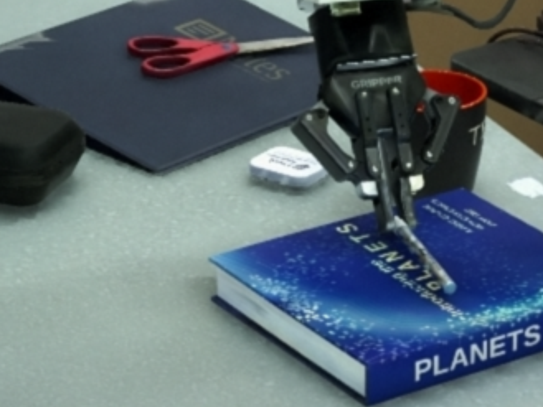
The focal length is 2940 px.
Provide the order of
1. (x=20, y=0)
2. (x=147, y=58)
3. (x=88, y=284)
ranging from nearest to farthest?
(x=88, y=284)
(x=147, y=58)
(x=20, y=0)

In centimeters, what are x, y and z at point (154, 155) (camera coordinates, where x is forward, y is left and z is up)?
(244.2, 9.7, 4.0)

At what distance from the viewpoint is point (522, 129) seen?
3.513 meters

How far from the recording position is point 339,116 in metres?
2.205

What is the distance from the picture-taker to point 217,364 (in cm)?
210.9

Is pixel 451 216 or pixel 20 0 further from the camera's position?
pixel 20 0

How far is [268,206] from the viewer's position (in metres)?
2.363

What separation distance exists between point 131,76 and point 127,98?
4.1 centimetres

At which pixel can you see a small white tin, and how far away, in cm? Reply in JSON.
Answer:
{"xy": [269, 170], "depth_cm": 239.5}

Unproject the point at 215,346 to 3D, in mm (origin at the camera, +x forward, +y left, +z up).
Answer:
(2136, 41, -104)

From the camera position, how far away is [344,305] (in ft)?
6.939

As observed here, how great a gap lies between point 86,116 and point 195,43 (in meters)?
0.161

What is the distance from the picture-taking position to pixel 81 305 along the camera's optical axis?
7.223 feet

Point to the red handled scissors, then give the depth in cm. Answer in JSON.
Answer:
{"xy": [192, 51], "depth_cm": 260.5}

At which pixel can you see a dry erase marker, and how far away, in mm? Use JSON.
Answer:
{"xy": [410, 239], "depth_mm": 2170}

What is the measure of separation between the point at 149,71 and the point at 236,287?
435mm

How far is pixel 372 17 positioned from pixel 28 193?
337 millimetres

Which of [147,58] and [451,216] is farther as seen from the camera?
[147,58]

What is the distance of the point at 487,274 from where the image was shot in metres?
2.160

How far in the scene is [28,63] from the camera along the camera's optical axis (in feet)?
8.442
